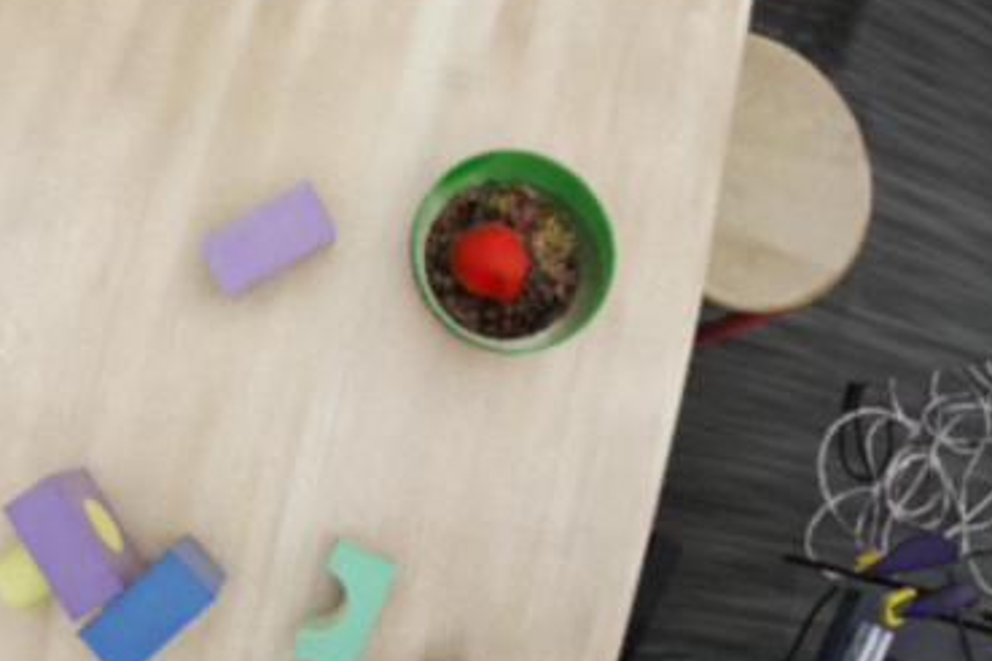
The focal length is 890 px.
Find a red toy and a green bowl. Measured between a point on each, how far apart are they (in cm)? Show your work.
Red toy: at (482, 272), depth: about 49.9 cm
Green bowl: at (463, 175), depth: about 51.4 cm
Gap in the image plane: about 6.1 cm
Depth gap = 51.4 - 49.9 = 1.5 cm
Distance = sqrt(gap in the image plane^2 + depth gap^2) = sqrt(6.1^2 + 1.5^2) = 6.3 cm
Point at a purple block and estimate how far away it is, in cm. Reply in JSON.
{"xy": [52, 517], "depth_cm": 44.2}
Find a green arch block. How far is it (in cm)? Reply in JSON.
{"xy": [361, 587], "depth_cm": 50.8}
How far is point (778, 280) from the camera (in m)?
0.938
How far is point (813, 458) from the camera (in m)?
1.688
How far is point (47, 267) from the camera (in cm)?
51.8
